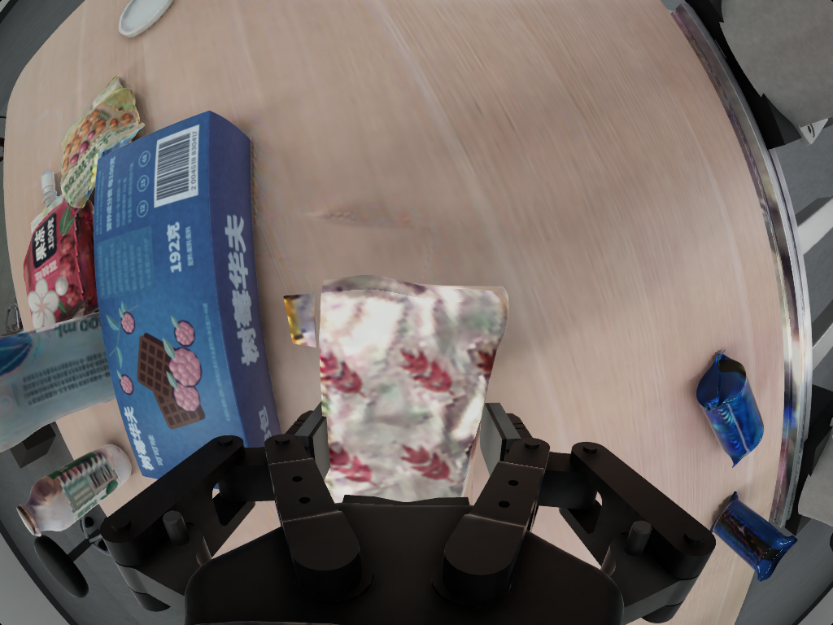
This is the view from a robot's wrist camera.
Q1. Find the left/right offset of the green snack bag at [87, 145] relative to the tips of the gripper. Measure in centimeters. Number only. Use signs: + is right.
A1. -22.7

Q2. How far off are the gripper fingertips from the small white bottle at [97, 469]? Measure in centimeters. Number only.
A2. 26.6

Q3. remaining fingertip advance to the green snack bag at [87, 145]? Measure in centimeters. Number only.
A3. 2.8

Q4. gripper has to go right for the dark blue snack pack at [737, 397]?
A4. yes

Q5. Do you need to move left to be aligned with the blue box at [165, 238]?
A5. yes

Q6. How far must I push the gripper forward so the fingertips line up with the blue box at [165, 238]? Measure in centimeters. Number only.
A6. 1.7

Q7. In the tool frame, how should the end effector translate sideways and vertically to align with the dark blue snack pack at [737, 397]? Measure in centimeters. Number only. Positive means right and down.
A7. 22.3, 1.4

